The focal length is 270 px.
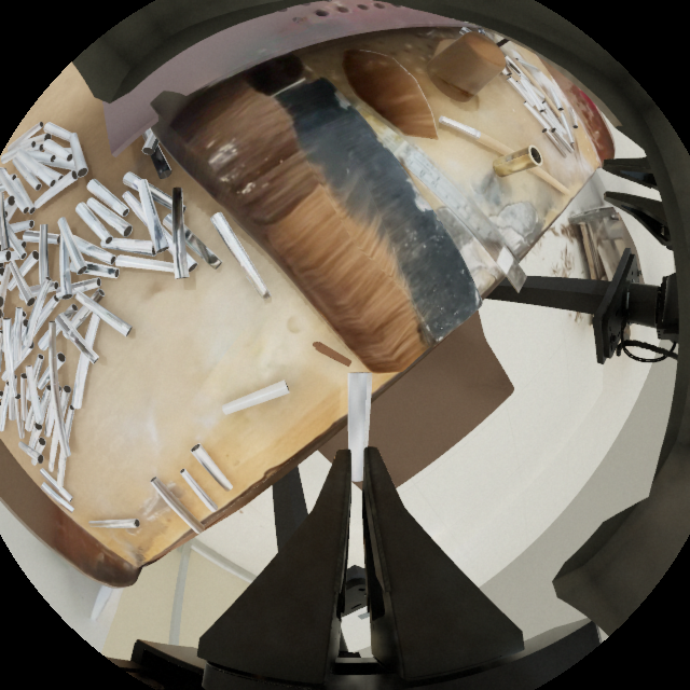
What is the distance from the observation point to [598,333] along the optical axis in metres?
0.25

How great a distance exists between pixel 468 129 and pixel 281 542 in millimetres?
527

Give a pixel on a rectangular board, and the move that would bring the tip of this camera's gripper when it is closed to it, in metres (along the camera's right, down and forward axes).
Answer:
[319,118], offset (-0.017, -0.154, 0.004)

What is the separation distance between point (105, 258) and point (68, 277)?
0.03 meters

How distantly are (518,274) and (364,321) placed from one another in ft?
0.49

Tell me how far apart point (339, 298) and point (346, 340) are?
0.101 feet

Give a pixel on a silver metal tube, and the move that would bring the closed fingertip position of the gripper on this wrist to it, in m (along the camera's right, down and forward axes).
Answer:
(360, 410), offset (0.001, -0.020, -0.005)

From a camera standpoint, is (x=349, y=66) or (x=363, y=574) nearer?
(x=349, y=66)

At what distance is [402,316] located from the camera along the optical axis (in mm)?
145

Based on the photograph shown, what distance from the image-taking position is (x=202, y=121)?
0.07 m

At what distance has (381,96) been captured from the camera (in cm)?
12.3

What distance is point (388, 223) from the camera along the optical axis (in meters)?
0.13

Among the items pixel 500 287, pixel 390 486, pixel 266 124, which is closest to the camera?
pixel 390 486

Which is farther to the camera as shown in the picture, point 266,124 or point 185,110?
point 266,124

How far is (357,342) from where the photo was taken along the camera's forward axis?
0.15 metres

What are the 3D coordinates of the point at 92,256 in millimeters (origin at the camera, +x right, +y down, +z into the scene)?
(-151, -53, 106)

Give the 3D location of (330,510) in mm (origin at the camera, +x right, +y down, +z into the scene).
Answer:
(-4, 41, 59)

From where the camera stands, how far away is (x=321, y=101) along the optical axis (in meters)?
0.10

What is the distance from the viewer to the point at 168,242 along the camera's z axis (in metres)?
0.12
